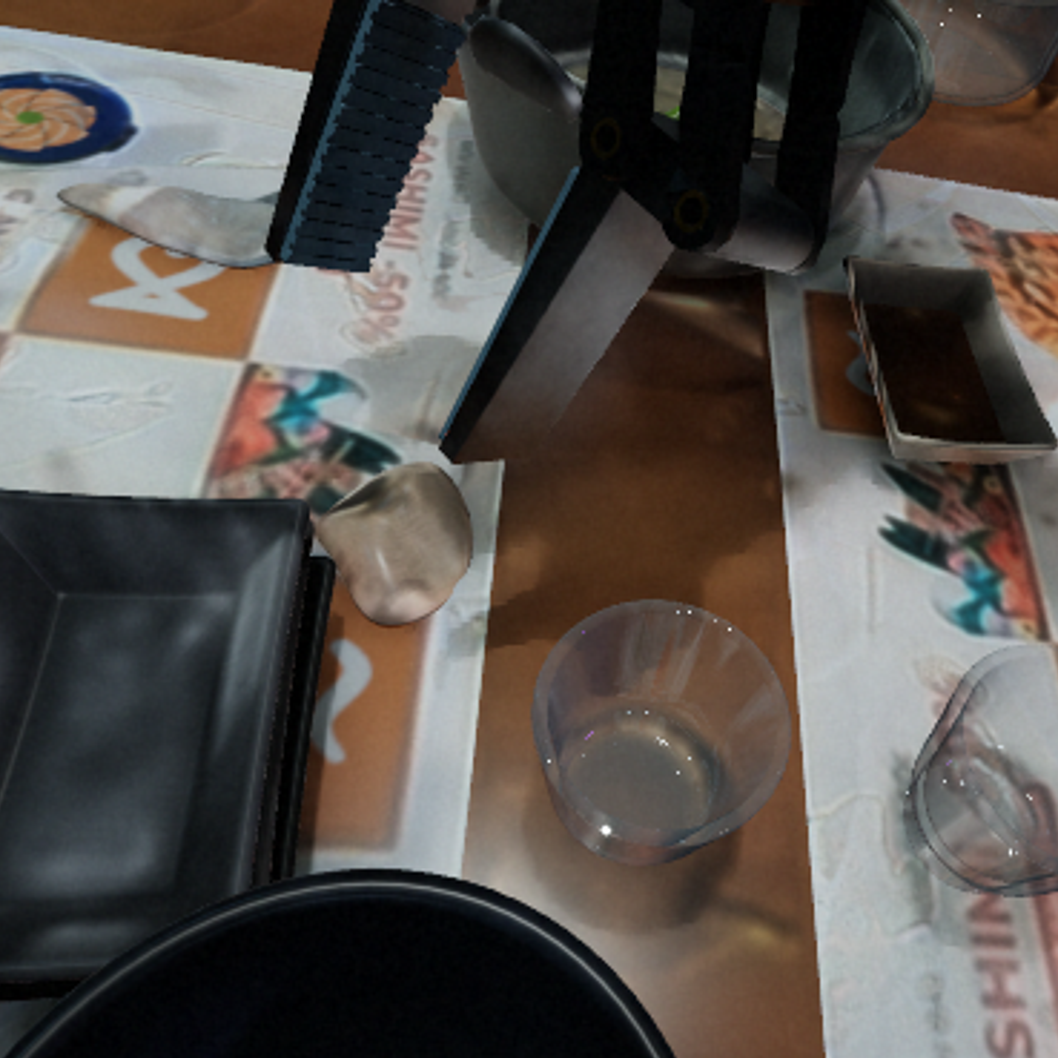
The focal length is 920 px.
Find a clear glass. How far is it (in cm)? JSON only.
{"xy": [1022, 732], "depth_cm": 23.4}
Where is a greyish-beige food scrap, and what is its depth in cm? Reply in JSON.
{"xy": [399, 569], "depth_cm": 24.6}
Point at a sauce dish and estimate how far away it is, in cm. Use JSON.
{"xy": [967, 348], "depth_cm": 33.2}
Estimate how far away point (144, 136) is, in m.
0.339
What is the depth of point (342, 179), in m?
0.197
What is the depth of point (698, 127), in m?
0.134
